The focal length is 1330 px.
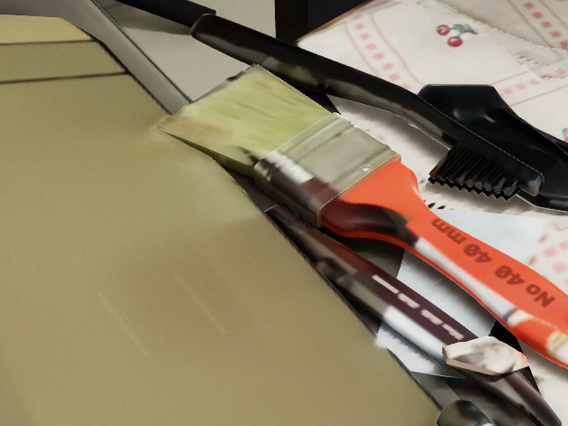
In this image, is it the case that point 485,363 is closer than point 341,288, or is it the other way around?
point 485,363

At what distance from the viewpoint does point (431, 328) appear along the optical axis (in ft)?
1.477

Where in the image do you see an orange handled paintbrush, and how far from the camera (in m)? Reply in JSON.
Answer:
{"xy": [351, 168], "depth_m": 0.494}

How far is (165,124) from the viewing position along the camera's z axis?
1.719ft

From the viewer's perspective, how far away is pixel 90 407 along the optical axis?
41.7 centimetres

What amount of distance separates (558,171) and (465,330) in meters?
0.082

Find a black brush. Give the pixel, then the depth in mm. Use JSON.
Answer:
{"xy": [465, 170], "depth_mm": 493}

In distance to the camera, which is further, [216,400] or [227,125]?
[227,125]

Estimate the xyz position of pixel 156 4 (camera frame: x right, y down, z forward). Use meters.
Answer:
(-0.172, -0.281, 1.788)

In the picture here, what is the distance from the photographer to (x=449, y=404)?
423 mm

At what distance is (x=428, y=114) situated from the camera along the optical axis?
51.1 centimetres

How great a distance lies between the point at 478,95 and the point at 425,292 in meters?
0.098

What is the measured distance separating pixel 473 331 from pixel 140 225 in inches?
4.91

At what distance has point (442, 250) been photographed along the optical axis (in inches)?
18.35

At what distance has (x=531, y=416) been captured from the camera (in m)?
0.426

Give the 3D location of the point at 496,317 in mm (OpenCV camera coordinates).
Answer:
(72, 35, 451)

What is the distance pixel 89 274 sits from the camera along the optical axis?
0.461 m

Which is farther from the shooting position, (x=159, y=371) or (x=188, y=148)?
(x=188, y=148)

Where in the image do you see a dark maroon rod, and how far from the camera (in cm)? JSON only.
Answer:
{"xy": [417, 325], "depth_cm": 45.2}

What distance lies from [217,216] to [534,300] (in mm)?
119
